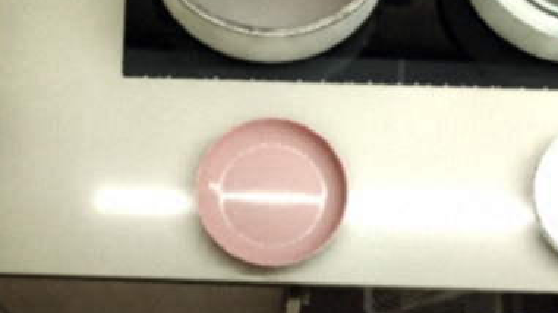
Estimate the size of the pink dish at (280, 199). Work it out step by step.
Real size ≈ 19.4 cm
Edge pixels: (218, 137), (325, 244)
Size in the image = sqrt((325 - 218)^2 + (244 - 137)^2) = 151 px
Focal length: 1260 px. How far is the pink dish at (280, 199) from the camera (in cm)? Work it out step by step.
Depth = focal length * real size / size in the image = 1260 * 19.4 / 151 = 161.9 cm
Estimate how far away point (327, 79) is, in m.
1.656
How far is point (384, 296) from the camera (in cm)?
224.9
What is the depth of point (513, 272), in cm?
161.9
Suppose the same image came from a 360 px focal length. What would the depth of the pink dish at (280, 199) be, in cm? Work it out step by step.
Depth = focal length * real size / size in the image = 360 * 19.4 / 151 = 46.3 cm
